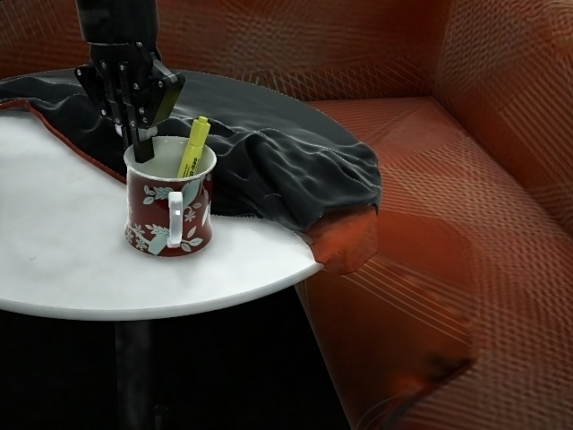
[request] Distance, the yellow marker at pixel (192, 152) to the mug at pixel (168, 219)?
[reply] 0.08 meters
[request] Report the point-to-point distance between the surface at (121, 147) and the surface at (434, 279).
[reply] 0.56 meters
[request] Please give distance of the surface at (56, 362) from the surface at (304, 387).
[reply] 0.52 meters
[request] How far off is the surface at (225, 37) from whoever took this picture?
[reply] 1.75 meters
